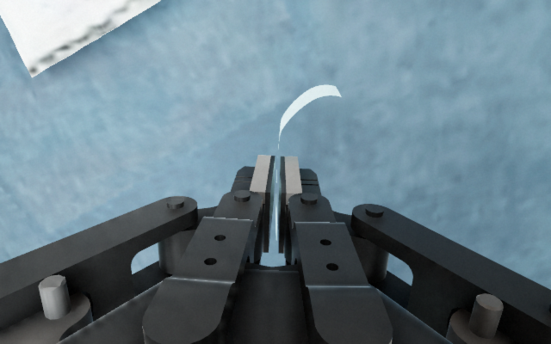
Seen from the camera, point (307, 177) lies at a depth of 14.8 centimeters.
The camera's distance to point (5, 339) comes out to 7.7 centimeters.
The z-distance from the camera to point (202, 234) is 9.0 centimeters.
The distance from point (133, 343) to point (484, 283) is 7.0 centimeters.
From the lens, point (484, 283) is about 8.5 centimeters away.
The distance of point (202, 234) from point (5, 339) is about 4.1 centimeters.
The camera is separated from point (133, 343) by 6.8 centimeters.
